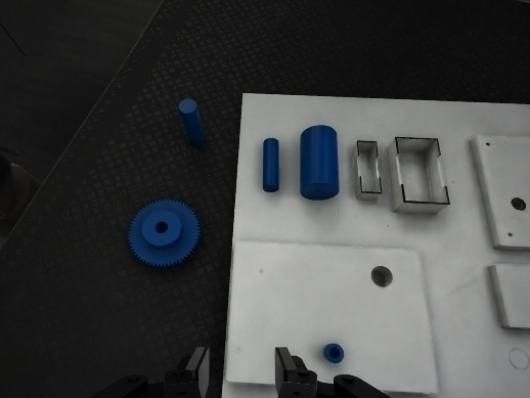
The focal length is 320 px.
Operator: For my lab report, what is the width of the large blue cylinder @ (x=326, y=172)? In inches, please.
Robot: About 1.3 in, judging by the image.
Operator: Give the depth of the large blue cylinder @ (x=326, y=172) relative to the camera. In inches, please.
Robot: It's roughly 10.3 in from the lens.
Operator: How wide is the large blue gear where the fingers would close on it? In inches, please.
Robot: Probably around 2.4 in.
